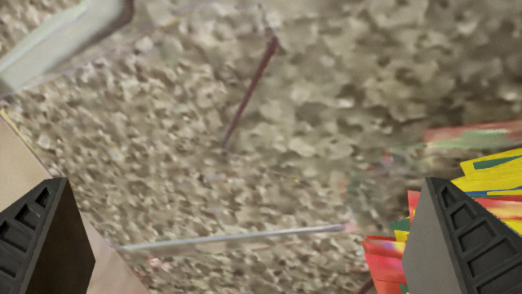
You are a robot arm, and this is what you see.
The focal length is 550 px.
Hey, is the hand aimed at the spot at (365, 6) to within about 36 mm?
no
How far do I shift left or right to line up with the spot at (126, 34)?
left: 71 mm
How far ahead of the fingertips, along the approach axis, is the spot at (365, 6)?
roughly 146 mm
How far does the spot at (519, 46) sit to either side of the jaws?
right: 116 mm
